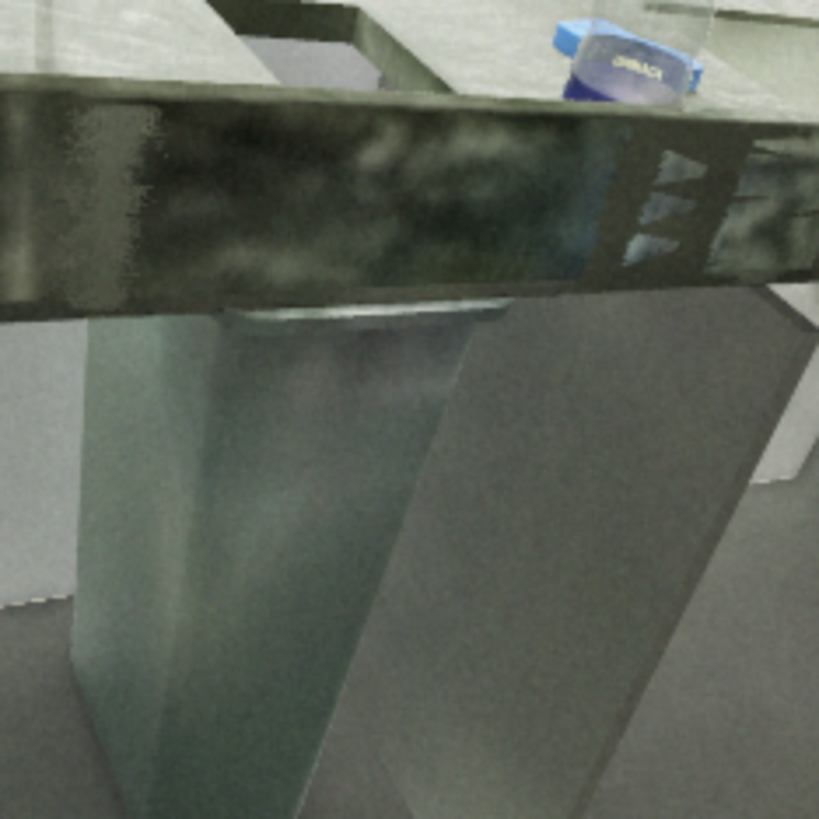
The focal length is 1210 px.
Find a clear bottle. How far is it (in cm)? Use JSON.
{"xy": [656, 36], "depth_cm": 62.3}
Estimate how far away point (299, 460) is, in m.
0.89
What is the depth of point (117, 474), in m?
1.08
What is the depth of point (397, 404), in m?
0.90
